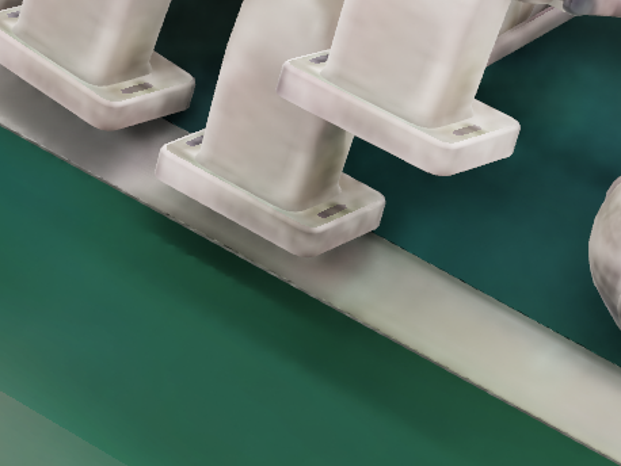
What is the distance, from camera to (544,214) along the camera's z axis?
5.446 ft

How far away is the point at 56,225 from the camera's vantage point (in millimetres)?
1673

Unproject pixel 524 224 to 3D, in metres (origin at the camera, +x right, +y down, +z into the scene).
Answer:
(0.091, -0.004, 1.657)

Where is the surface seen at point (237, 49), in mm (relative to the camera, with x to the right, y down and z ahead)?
(-30, -76, 1617)

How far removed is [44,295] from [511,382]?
20.4 cm

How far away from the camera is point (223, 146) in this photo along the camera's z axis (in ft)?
5.346

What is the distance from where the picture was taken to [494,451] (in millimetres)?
1581

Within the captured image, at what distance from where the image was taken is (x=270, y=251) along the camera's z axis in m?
1.655

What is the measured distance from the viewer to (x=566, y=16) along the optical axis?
1703 millimetres

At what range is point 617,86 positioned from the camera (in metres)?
1.706

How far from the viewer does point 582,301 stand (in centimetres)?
162.8

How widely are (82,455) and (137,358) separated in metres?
0.054

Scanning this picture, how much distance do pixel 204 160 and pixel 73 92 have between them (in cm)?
7.3

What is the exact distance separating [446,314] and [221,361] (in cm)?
9.6

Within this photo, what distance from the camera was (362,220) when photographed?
1.640m

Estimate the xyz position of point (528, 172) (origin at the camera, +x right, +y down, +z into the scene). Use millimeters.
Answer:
(94, -26, 1676)

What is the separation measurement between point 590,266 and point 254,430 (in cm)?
15.3
